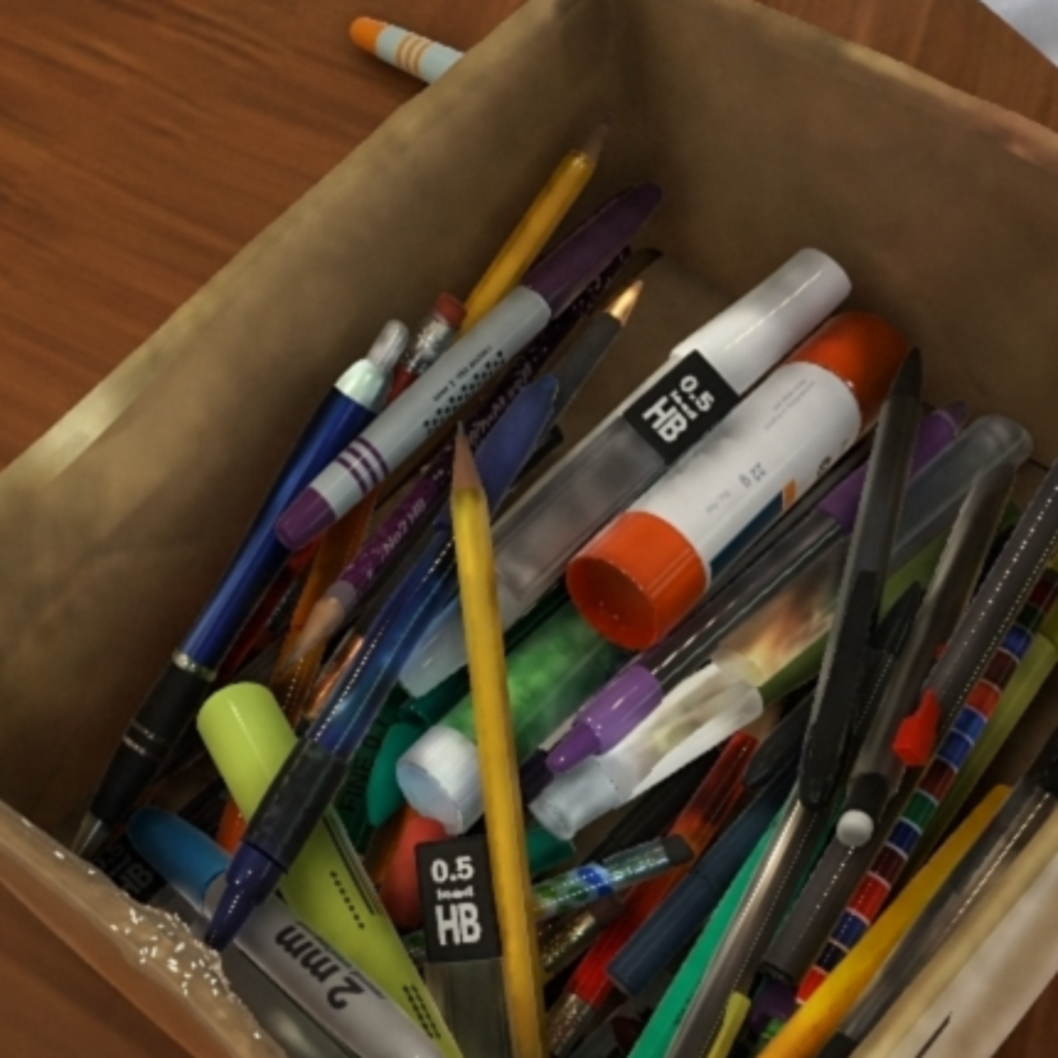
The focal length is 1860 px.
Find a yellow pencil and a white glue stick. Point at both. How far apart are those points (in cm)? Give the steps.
Yellow pencil: pixel (498, 729), depth ≈ 37.1 cm
White glue stick: pixel (704, 520), depth ≈ 39.7 cm
Difference across the image ≈ 6.0 cm
Depth difference = 39.7 − 37.1 = 2.6 cm
Total distance = √(difference across the image² + depth difference²) = √(6.0² + 2.6²) = 6.5 cm
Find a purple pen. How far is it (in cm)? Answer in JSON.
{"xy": [665, 672], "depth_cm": 38.0}
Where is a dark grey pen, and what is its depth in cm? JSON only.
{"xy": [879, 522], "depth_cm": 39.0}
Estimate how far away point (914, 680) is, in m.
0.360
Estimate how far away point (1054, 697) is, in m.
0.413
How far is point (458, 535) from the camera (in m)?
0.378
